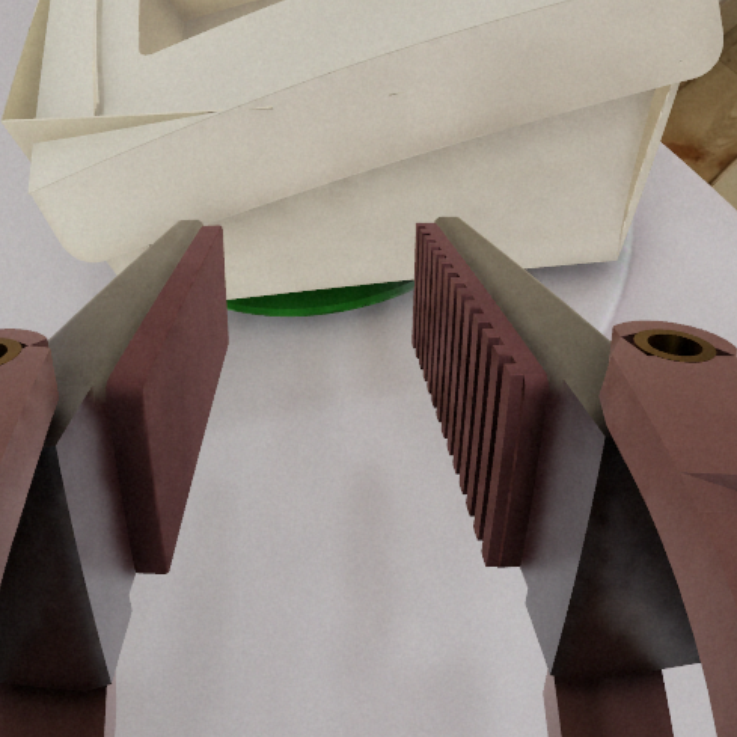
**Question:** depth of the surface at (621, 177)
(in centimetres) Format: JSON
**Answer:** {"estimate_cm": 14.6}

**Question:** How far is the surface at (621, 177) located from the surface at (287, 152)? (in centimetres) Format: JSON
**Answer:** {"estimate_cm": 7.4}

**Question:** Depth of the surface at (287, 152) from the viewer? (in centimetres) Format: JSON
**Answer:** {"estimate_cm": 11.7}

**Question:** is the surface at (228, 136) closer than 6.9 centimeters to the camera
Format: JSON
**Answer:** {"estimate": false}

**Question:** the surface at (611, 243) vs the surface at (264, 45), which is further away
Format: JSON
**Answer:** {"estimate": "surface at (611, 243)"}

